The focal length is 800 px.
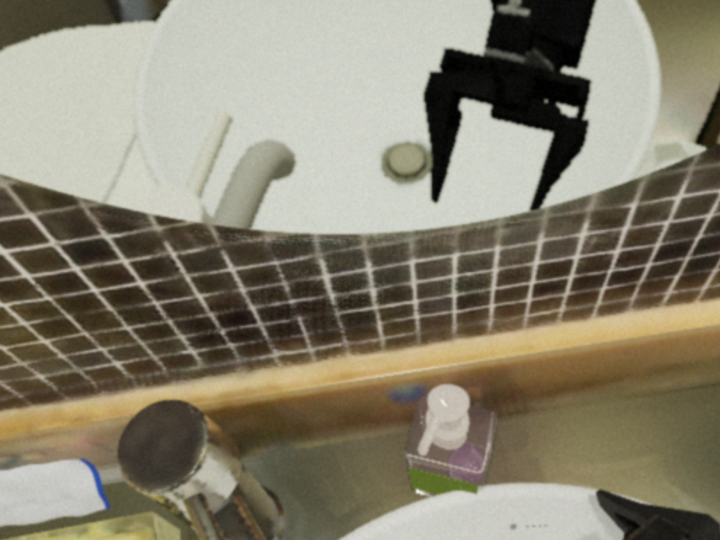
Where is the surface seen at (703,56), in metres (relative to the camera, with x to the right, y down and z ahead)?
(0.124, -0.077, 0.284)

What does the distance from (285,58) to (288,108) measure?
0.02 m

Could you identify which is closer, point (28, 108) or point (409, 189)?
point (28, 108)

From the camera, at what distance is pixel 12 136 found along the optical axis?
280 mm

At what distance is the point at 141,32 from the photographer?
0.811ft

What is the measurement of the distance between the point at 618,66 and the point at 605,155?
2.10 inches

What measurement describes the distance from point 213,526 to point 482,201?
0.643ft

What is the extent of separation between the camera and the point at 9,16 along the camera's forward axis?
23.7 centimetres

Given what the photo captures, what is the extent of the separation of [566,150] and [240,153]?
131 millimetres

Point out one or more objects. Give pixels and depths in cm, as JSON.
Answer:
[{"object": "chrome tap", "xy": [176, 444], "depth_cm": 37.8}]

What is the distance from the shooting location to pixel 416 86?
11.07 inches

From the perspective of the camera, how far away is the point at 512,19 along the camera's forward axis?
259 mm

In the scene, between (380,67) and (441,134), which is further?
(441,134)

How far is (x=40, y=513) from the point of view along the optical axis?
51.4 centimetres

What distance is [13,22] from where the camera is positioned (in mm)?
239

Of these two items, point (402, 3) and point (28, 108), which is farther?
point (28, 108)

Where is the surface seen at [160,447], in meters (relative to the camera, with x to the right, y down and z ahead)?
(-0.093, 0.084, 0.379)

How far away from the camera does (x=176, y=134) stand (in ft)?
0.95
